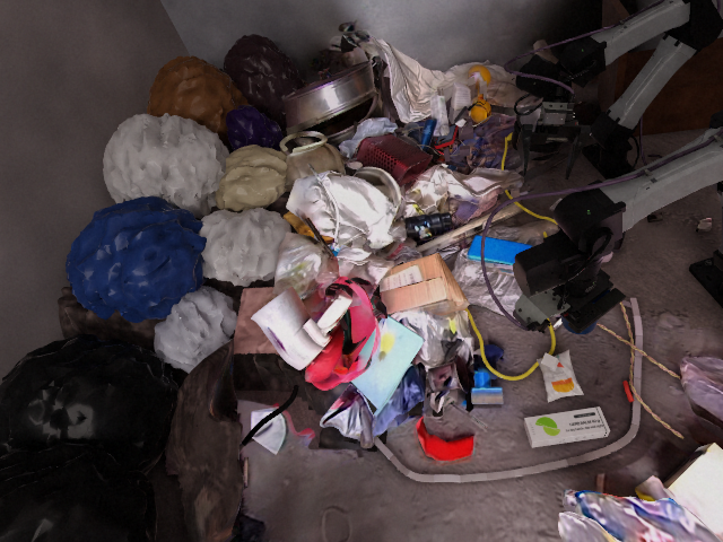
Hey, which is nearer the camera, the translucent bag @ x=302, y=252 or pixel x=538, y=466?
Pixel x=538, y=466
How far does the camera sit from the light blue rectangular slab @ x=398, y=355? (in metres)
~0.989 m
does pixel x=526, y=316 sit closer to the lens than pixel x=134, y=213 does
Yep
Which of these two is further from the camera: the blue bag @ x=129, y=271, pixel x=411, y=112?
Pixel x=411, y=112
How far is pixel x=243, y=440 from where the picture was taken? (in metres)
~1.014 m
Depth of pixel x=7, y=35 from the viewer? (in metres)
~1.128 m
Distance between the translucent bag @ x=302, y=252 and pixel x=411, y=112 please
(in metres)
~0.729 m
distance from the blue bag @ x=129, y=271 to pixel x=526, y=316? (in metres)
~0.785 m
